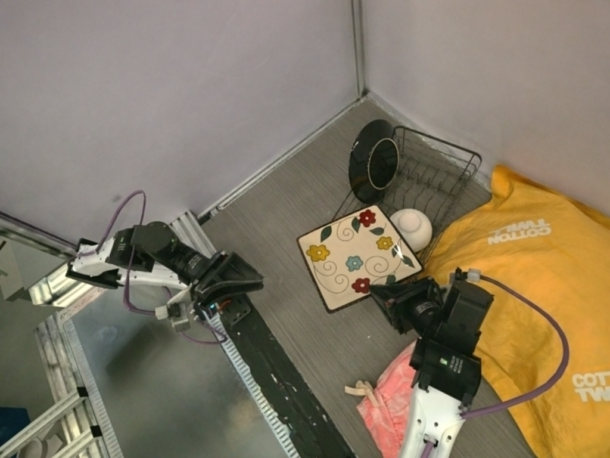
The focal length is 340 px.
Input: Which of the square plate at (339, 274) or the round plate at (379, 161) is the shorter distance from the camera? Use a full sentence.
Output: Between the square plate at (339, 274) and the round plate at (379, 161), the one more in the foreground is the square plate.
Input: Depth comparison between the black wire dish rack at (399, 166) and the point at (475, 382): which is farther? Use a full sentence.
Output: Comparing the black wire dish rack at (399, 166) with the point at (475, 382), the object at greater depth is the black wire dish rack at (399, 166).
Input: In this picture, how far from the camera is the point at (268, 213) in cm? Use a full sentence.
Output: The point at (268, 213) has a depth from the camera of 105 cm.
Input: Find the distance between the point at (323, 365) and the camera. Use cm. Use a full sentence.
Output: The distance from the camera to the point at (323, 365) is 85 cm.
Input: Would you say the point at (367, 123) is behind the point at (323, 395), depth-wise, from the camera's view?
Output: yes
